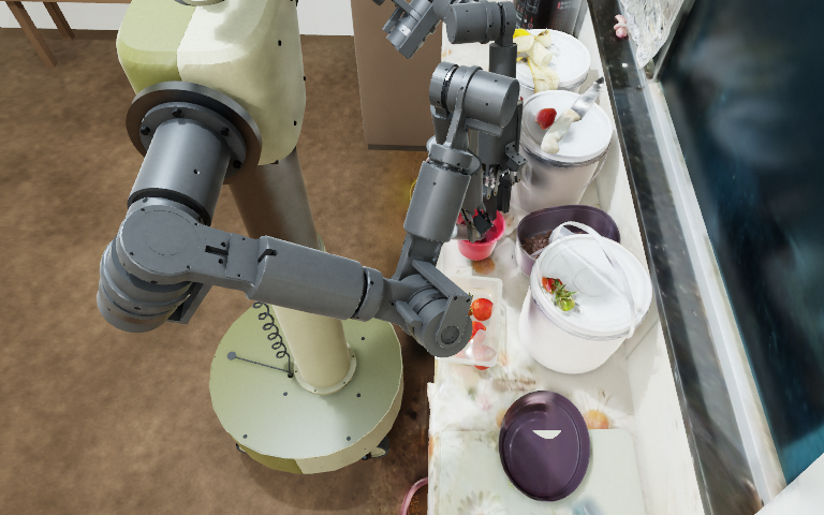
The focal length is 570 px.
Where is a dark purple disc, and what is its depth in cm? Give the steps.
Pixel: (532, 459)
Endpoints: (544, 390), (544, 501)
Size in the image = 501 - 390 = 111 px
Real size ~ 17.6 cm
Distance from the camera = focal length * real size / size in the image = 570 * 17.6 / 111 = 90.4 cm
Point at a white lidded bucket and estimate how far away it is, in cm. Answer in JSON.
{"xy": [542, 327], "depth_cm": 91.3}
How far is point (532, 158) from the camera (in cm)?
108.8
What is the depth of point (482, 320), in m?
1.036
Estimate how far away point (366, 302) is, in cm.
66.2
